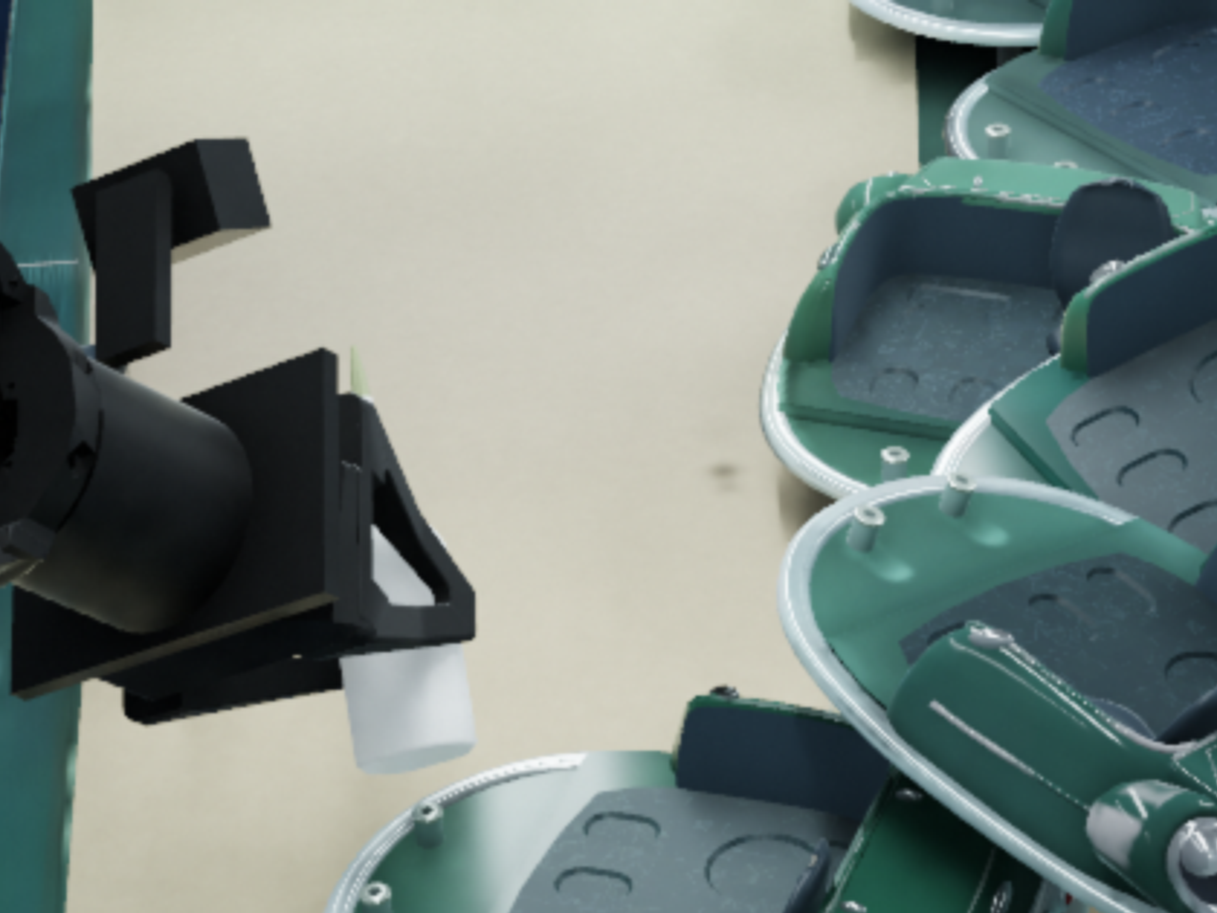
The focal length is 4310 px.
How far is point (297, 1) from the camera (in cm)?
167.7
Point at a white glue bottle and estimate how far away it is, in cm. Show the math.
Position in the image: (424, 705)
Opposite edges: (348, 719), (469, 700)
Size in pixels = √((469 − 348)² + (719 − 700)²) = 122 px
Real size ≈ 3.3 cm
Distance from the camera = focal length × real size / size in pixels = 4310 × 3.3 / 122 = 116.6 cm
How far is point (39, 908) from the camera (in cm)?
119.2
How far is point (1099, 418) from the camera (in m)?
1.24
